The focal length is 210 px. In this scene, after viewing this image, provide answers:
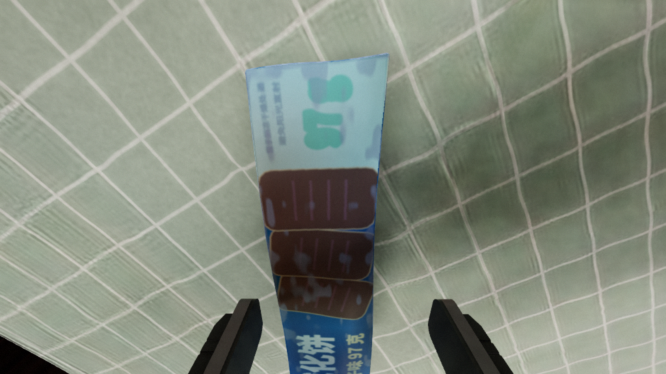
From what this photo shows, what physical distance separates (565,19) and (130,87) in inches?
9.11

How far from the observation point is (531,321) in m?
0.187

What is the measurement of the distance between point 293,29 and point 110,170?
5.48 inches

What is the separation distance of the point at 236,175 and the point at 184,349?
188 millimetres

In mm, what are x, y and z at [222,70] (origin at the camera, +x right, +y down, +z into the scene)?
(-58, -62, 110)

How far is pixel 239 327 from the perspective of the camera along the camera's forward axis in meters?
0.077

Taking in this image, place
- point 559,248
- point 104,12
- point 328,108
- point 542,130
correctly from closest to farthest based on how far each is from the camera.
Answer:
point 328,108
point 104,12
point 542,130
point 559,248

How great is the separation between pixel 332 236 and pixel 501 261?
0.153 metres

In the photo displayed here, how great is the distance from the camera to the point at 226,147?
125 mm

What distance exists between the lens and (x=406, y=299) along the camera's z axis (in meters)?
0.176

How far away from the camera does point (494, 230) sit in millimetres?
151

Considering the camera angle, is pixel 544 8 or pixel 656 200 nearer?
pixel 544 8

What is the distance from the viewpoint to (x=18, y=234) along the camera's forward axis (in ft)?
0.475

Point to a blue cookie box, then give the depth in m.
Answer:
[291,116], 0.073 m

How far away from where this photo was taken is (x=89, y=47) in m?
0.107

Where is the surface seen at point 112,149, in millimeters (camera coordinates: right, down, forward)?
(-132, -22, 125)

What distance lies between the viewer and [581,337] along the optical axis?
0.197 meters

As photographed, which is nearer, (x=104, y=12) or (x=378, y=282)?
(x=104, y=12)
